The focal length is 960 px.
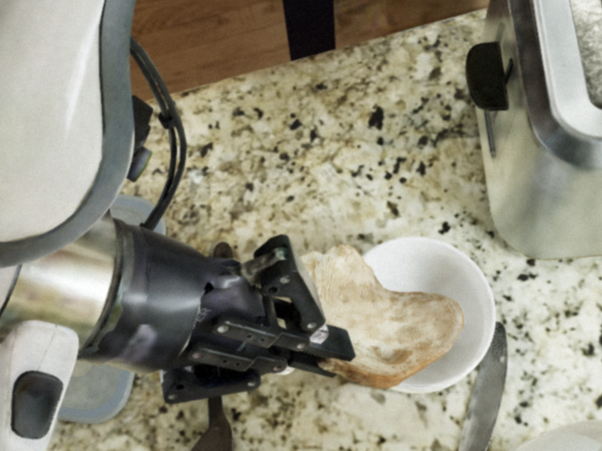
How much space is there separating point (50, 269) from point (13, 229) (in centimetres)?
11.6

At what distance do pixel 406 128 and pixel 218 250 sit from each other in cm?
18.1

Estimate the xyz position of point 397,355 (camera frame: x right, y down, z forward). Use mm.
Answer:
(61, 82, 620)

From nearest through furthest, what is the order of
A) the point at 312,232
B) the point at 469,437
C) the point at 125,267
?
the point at 125,267 < the point at 469,437 < the point at 312,232

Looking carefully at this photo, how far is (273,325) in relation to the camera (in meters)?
0.550

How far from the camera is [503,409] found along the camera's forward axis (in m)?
0.699

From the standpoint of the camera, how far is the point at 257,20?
1859 mm

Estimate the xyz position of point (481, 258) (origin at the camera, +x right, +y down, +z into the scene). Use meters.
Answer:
(0.136, 0.025, 0.735)

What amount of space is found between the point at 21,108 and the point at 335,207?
453 millimetres

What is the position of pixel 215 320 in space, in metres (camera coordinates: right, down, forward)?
(-0.046, 0.051, 0.527)

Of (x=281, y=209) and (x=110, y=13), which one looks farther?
(x=281, y=209)

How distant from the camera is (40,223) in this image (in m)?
0.338

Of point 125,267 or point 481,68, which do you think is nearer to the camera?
point 125,267

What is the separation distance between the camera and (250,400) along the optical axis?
2.333 ft

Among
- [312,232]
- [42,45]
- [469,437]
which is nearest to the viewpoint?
[42,45]

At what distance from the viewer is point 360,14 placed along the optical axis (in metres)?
1.850

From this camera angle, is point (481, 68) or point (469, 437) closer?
point (481, 68)

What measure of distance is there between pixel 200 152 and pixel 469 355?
0.265 meters

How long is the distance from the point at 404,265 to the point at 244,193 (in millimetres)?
141

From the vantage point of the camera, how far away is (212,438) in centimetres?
67.6

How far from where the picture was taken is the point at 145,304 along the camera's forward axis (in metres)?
0.486

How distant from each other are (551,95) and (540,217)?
0.365ft

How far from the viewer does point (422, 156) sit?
2.509ft
